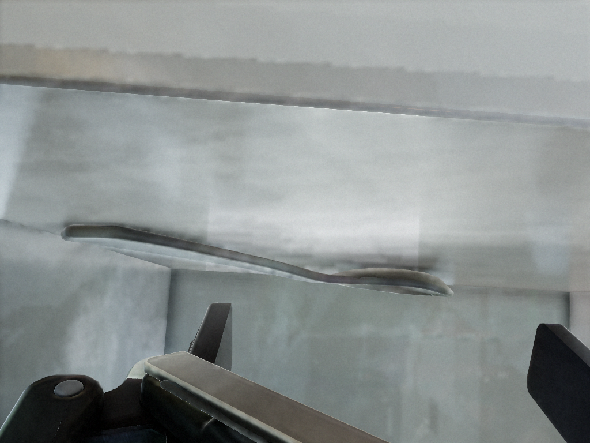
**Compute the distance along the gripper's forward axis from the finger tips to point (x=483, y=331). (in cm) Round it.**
14 cm

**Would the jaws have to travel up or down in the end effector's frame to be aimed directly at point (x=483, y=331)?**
Down

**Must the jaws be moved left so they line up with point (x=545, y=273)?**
No

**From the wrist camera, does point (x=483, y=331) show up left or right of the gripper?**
Right

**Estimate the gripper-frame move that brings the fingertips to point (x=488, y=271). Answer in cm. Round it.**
Right: 4 cm, up: 1 cm, forward: 2 cm

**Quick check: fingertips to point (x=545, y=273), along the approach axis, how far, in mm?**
8 mm

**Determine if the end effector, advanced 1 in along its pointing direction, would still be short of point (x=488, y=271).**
No

